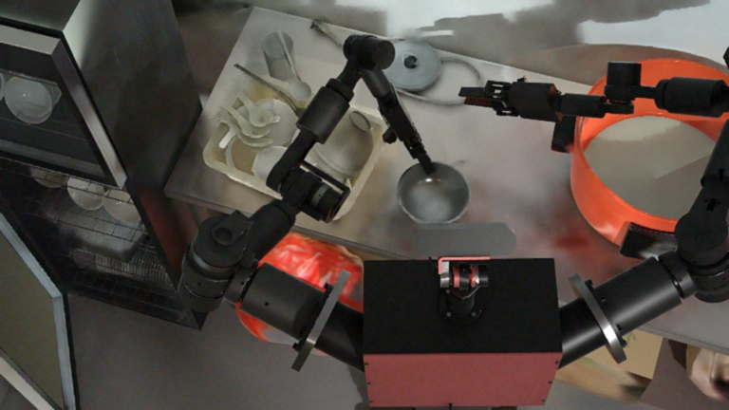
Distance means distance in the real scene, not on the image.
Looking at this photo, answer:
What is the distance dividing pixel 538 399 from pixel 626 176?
75.8 cm

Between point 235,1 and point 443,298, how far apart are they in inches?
53.88

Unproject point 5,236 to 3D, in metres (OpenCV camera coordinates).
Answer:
(-0.962, 0.085, 2.692)

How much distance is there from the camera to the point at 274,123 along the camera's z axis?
238.2 centimetres

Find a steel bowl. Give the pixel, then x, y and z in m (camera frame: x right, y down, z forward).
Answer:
(432, 201), at (0.157, -0.008, 2.325)

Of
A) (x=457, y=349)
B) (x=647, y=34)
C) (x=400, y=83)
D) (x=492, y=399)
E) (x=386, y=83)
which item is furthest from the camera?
(x=400, y=83)

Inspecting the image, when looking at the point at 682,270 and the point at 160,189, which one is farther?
the point at 160,189

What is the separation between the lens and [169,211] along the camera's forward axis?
2.514m

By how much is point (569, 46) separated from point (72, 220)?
147.8cm

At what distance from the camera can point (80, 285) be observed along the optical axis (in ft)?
10.167

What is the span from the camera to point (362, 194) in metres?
2.388

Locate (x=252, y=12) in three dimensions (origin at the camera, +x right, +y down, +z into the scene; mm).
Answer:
(-296, -511, 2669)

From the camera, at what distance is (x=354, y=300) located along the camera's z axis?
9.123ft

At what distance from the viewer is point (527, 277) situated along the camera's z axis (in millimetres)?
1636

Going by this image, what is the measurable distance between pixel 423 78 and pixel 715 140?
2.342 ft

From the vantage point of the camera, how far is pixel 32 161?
2.210m

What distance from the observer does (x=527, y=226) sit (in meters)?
2.327

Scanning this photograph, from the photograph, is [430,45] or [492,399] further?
[430,45]
